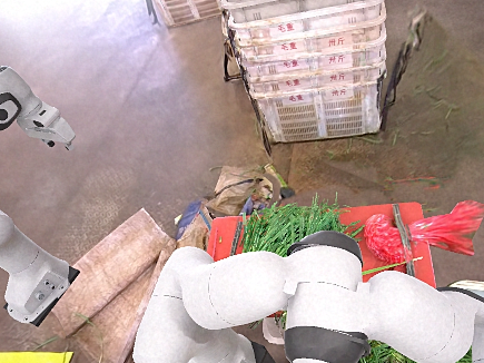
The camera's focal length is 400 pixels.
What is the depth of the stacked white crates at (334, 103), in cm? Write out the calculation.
Real size ≈ 56.2 cm
Edges: (265, 116), (381, 96)
Apparent size = √((381 − 265)² + (116 − 96)²) = 118 px
Depth = focal length × real size ÷ apparent size = 400 × 56.2 ÷ 118 = 190.5 cm
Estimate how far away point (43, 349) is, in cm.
169.4
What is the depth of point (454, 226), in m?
1.233
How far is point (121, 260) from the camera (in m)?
1.874
